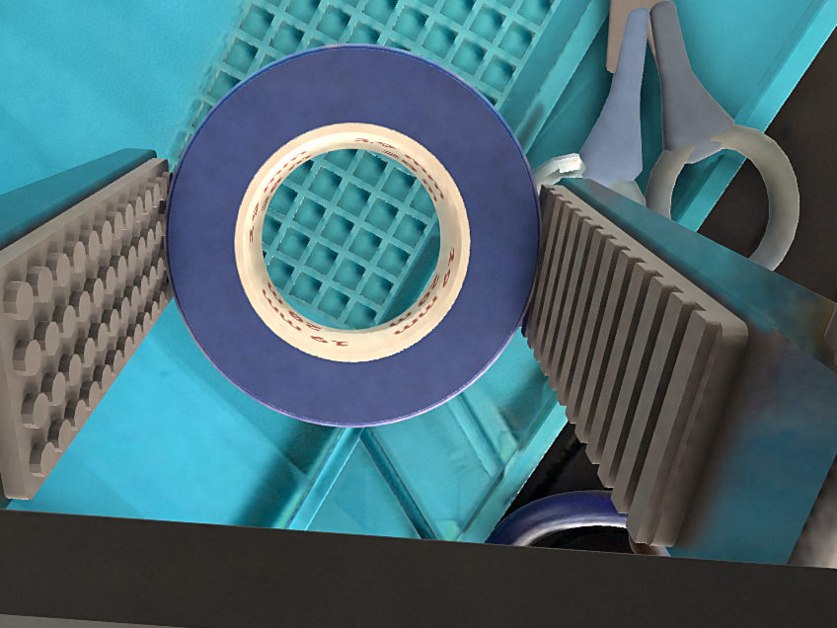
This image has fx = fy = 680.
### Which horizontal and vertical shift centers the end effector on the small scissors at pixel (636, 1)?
right by 6.0 cm and up by 3.5 cm

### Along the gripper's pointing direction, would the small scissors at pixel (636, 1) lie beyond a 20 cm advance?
no

